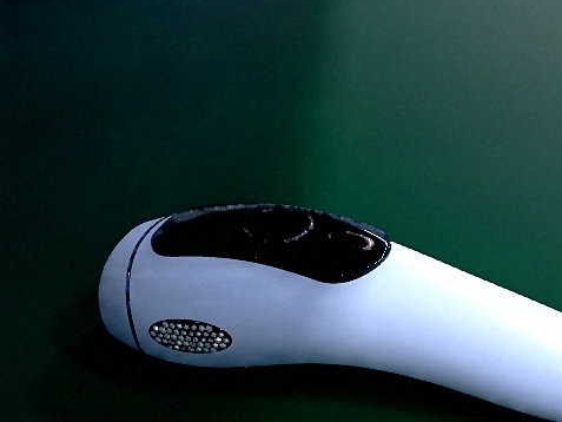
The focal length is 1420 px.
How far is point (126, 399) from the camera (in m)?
0.535
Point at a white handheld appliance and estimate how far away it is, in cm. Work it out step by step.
Position in the image: (217, 259)
Opposite edges: (352, 365), (373, 227)
Apparent size = sqrt((373 - 352)^2 + (365 - 227)^2) = 140 px
Actual size: about 5.2 cm
Distance = focal length * actual size / apparent size = 1420 * 5.2 / 140 = 52.7 cm
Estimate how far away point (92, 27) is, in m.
0.868
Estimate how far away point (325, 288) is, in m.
0.505
